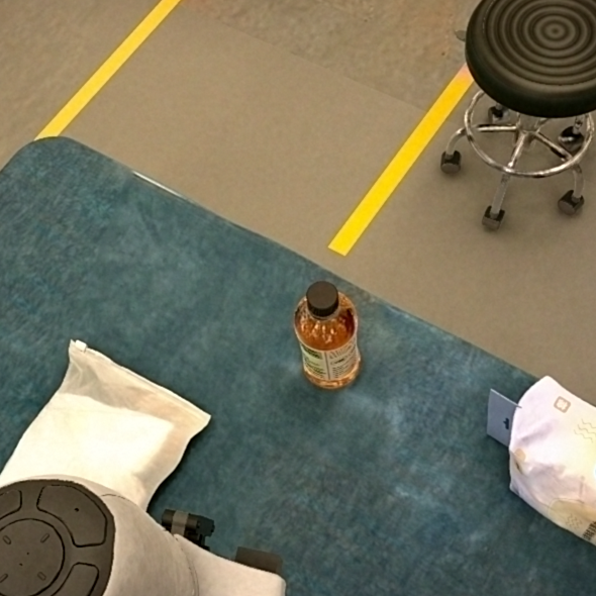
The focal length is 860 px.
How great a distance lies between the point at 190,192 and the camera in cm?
200.2

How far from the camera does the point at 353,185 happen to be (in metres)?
1.978

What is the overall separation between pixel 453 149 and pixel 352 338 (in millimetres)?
1141

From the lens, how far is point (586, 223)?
6.210 feet

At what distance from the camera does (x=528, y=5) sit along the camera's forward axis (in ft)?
5.190

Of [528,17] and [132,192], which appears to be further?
[528,17]

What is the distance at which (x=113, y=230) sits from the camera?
1.100m

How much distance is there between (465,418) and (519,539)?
140 mm

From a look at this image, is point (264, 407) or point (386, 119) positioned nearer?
point (264, 407)

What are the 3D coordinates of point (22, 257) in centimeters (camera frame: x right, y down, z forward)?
(-35.6, -5.3, 109.3)

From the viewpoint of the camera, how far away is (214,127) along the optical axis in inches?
81.78

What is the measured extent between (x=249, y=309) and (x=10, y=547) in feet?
2.329

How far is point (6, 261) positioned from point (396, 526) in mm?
590

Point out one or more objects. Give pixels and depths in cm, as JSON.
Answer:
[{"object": "white tissue pack", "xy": [556, 456], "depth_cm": 82.4}, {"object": "bottle", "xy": [324, 368], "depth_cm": 91.4}, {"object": "stool", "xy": [557, 41], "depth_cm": 154.6}]

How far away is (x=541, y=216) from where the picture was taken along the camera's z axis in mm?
1908

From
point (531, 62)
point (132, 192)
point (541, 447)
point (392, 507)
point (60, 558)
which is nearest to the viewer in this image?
point (60, 558)

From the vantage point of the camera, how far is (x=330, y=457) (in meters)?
0.953

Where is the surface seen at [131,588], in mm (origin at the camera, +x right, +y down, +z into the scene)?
(-68, 119, 348)
